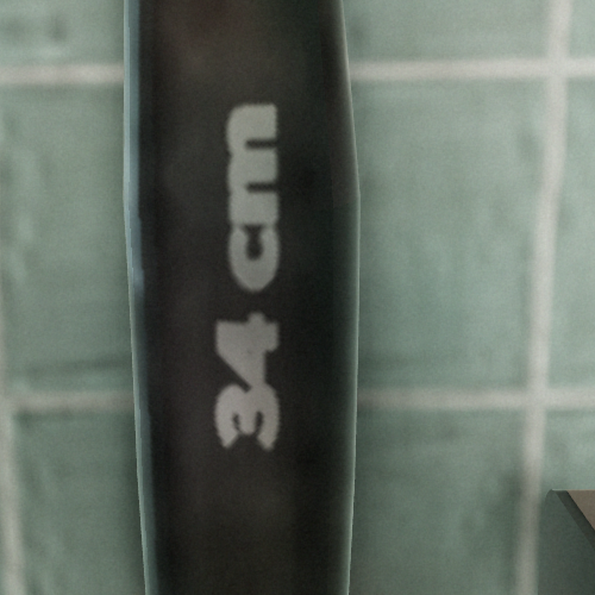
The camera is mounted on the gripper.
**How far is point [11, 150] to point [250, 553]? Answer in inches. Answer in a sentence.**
The straight-line distance between point [11, 150] and point [250, 553] is 2.5 inches.

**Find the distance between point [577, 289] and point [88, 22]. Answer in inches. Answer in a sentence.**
As the crow flies, point [577, 289] to point [88, 22] is 3.1 inches.

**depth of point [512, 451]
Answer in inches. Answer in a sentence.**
Point [512, 451] lies at roughly 6.8 inches from the camera.

